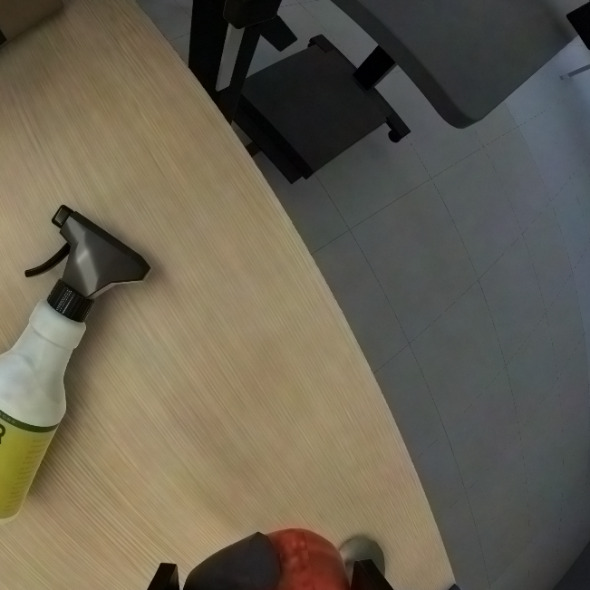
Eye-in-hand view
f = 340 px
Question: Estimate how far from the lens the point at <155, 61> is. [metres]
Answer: The point at <155, 61> is at a depth of 0.238 m.

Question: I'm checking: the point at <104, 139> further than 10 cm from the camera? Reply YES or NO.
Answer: YES

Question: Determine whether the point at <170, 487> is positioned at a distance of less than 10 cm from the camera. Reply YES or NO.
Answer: NO

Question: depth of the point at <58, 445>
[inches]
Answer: The camera is separated from the point at <58, 445> by 8.2 in.

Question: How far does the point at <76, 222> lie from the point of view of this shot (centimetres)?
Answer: The distance from the camera to the point at <76, 222> is 18.2 cm.

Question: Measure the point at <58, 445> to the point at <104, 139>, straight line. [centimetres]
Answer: A string stretched from the point at <58, 445> to the point at <104, 139> would measure 26.0 cm.

